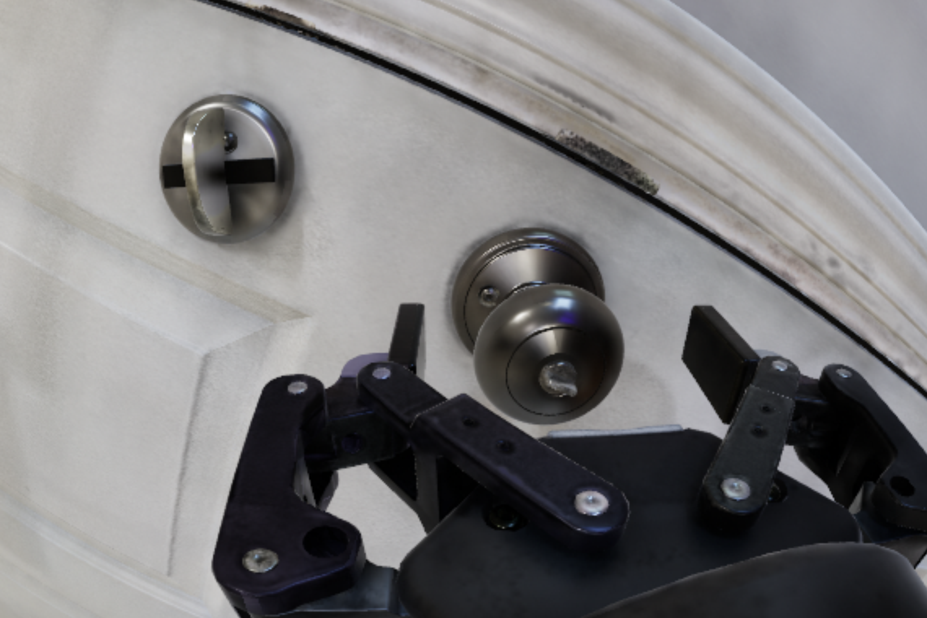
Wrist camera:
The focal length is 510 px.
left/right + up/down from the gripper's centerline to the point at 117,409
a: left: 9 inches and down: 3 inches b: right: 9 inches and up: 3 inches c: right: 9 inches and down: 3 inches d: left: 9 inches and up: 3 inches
a
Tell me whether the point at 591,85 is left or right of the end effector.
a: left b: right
b
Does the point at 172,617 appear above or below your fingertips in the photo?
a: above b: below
b
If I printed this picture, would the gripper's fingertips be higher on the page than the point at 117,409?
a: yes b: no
a
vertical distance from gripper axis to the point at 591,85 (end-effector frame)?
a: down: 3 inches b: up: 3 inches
b
